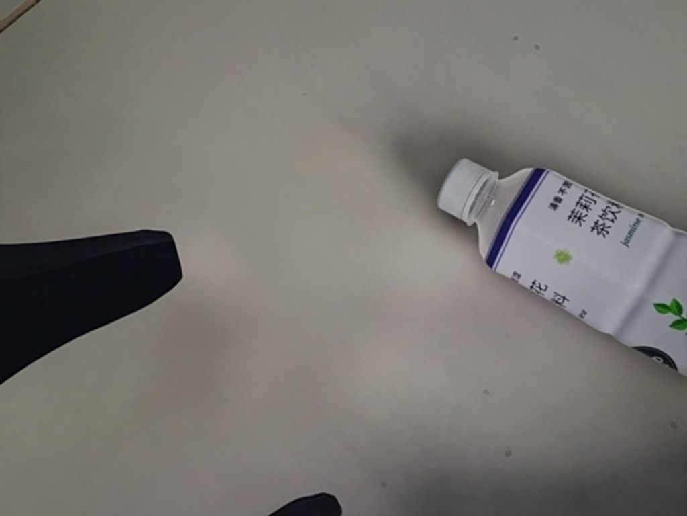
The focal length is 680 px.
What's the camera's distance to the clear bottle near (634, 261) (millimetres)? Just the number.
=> 315
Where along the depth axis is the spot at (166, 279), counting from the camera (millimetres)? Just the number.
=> 202
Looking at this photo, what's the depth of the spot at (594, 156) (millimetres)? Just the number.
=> 400
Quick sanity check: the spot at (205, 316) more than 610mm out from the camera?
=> Nope.
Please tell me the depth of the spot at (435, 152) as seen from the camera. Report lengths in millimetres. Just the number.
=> 416
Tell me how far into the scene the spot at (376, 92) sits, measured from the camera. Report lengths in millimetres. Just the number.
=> 435
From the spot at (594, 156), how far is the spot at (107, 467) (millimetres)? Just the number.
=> 332
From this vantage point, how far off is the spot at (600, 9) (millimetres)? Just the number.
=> 431
